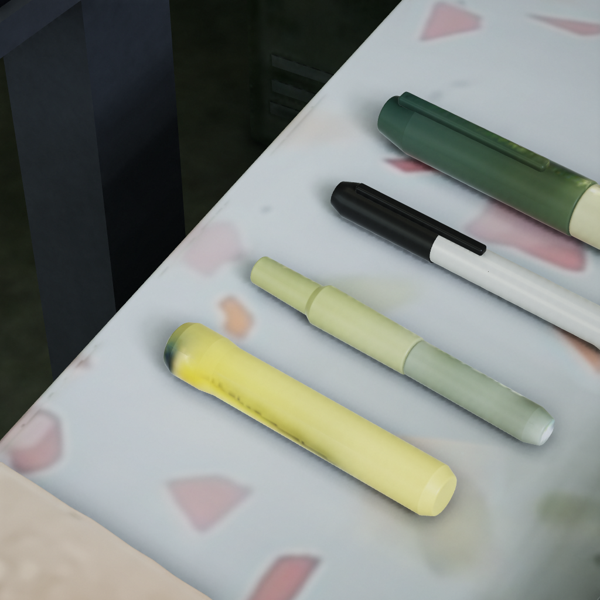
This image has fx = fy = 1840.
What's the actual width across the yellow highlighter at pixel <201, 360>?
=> about 1.3 cm
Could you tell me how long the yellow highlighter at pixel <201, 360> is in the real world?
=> about 7.8 cm
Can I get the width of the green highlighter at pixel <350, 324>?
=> about 1.0 cm
